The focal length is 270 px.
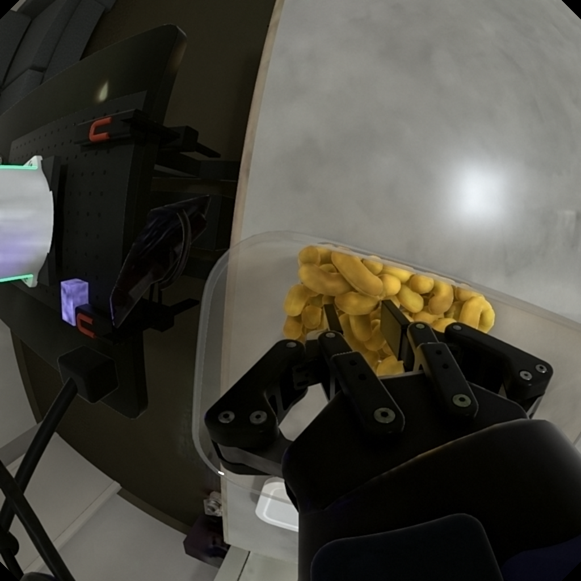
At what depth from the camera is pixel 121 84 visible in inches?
9.29

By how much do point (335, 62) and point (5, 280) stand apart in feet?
1.475

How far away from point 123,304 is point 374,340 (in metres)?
0.228

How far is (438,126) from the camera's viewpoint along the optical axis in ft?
0.563

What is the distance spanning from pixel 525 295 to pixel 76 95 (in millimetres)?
628

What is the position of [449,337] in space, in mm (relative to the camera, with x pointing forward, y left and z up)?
(112, -75, -22)

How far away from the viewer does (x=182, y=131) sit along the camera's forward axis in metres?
0.260

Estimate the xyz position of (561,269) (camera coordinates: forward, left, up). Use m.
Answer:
(0.165, -0.251, 0.019)

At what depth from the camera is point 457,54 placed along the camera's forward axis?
5.80 inches

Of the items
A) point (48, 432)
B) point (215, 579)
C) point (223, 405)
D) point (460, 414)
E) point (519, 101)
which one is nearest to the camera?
point (460, 414)

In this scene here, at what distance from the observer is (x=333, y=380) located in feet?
0.329

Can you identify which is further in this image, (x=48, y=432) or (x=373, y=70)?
(x=48, y=432)

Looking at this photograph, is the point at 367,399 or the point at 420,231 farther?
the point at 420,231

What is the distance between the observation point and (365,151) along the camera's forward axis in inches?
7.51

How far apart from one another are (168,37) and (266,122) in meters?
0.214

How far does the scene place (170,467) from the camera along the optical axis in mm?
1462

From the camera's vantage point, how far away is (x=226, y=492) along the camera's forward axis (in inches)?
12.21

